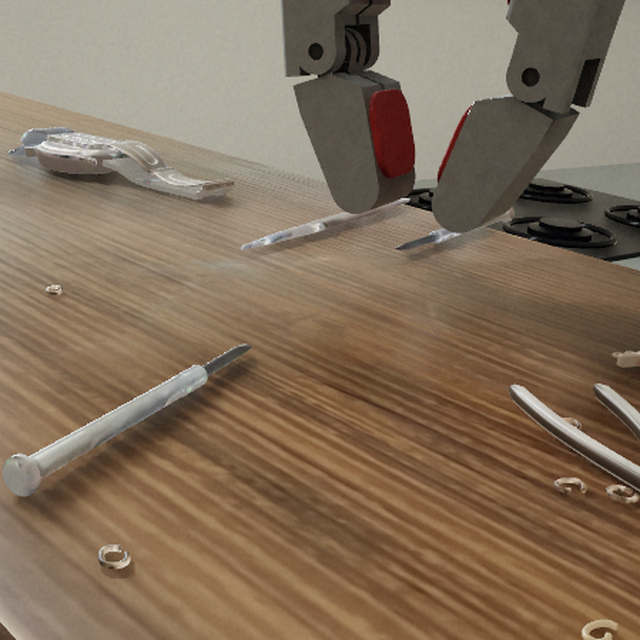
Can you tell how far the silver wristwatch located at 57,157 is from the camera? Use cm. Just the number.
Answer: 51.7
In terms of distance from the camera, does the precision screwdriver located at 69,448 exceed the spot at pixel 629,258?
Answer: Nope
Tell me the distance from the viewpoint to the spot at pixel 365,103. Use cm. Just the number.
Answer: 36.6
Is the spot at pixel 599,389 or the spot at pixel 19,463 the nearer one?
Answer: spot at pixel 19,463
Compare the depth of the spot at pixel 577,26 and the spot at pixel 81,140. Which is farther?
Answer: spot at pixel 81,140
